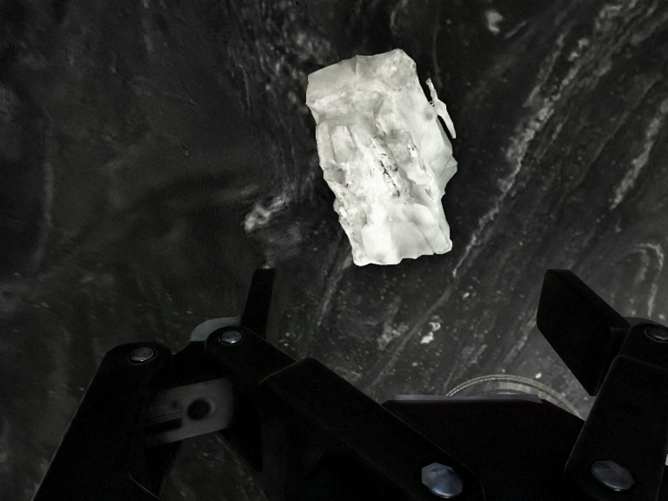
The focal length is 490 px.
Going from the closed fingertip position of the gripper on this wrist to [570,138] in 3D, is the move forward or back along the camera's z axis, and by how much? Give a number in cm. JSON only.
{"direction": "forward", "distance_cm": 8.0}

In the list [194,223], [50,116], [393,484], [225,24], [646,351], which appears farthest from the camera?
[50,116]

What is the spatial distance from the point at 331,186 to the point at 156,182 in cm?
14.6

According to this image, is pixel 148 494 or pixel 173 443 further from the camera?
pixel 173 443

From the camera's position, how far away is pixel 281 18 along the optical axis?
0.946 feet

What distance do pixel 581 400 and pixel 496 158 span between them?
0.140 metres

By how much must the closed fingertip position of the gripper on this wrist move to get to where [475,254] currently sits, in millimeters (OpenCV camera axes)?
(55, -7, 104)

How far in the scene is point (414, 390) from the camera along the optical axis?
0.984 ft

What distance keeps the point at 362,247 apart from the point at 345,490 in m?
0.195

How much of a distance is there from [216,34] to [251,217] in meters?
0.114

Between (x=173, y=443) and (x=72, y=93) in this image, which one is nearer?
(x=173, y=443)

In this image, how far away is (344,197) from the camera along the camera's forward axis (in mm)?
252

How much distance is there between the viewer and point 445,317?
11.27 inches

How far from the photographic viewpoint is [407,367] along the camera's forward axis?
0.980 feet

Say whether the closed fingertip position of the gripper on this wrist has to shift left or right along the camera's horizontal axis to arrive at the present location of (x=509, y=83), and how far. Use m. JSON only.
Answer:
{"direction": "right", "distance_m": 0.067}

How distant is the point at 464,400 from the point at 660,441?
0.032 m

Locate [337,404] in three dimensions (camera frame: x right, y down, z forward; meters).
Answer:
(0.001, 0.026, 0.084)

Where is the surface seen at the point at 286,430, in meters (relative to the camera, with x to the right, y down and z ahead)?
(-0.009, 0.033, 0.091)

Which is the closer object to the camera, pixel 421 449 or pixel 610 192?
pixel 421 449

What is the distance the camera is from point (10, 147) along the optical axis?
37.0 centimetres

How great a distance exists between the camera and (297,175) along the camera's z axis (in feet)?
0.988

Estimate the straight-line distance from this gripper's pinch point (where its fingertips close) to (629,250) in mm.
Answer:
149

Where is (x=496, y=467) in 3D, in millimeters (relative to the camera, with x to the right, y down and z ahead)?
(26, 35, 80)

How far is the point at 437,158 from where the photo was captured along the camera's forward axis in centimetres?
26.1

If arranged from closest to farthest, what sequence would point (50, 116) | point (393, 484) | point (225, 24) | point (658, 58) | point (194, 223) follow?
point (393, 484), point (658, 58), point (225, 24), point (194, 223), point (50, 116)

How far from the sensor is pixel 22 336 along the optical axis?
399 mm

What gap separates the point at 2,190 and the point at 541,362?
401mm
